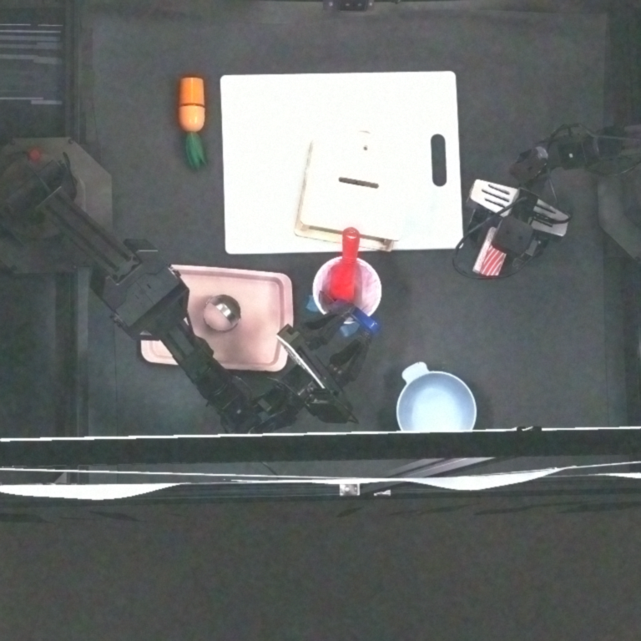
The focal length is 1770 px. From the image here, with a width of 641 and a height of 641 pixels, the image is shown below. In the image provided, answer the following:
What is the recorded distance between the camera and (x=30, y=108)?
2685 millimetres

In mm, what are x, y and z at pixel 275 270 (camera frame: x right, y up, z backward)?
(-69, 75, -2682)

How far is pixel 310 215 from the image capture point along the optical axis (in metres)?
2.580

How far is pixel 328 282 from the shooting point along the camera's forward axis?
2.677 meters

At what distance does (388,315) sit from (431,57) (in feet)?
1.344

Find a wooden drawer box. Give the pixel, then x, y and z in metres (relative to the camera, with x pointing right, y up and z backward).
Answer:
(317,212), at (-0.004, 0.157, -2.581)

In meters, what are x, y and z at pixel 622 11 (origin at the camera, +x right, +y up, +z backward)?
(0.469, 0.481, -2.756)

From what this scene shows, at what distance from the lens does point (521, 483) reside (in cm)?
265.8

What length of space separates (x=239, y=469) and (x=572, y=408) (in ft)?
1.684

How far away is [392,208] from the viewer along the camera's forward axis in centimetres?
259.1

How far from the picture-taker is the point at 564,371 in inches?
106.20

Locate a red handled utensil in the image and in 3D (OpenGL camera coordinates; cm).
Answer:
(347, 271), at (4.0, 7.1, -259.7)

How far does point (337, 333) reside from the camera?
2678mm

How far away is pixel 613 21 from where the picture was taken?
2773 millimetres

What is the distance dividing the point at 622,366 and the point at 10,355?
0.924 metres

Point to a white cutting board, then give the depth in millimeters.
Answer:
(285, 130), 2704 millimeters

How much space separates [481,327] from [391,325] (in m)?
0.138

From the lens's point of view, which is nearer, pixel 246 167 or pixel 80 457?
pixel 80 457

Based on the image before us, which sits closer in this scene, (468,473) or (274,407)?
(274,407)

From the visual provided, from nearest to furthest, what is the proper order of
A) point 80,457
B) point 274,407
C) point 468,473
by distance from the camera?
point 80,457 → point 274,407 → point 468,473
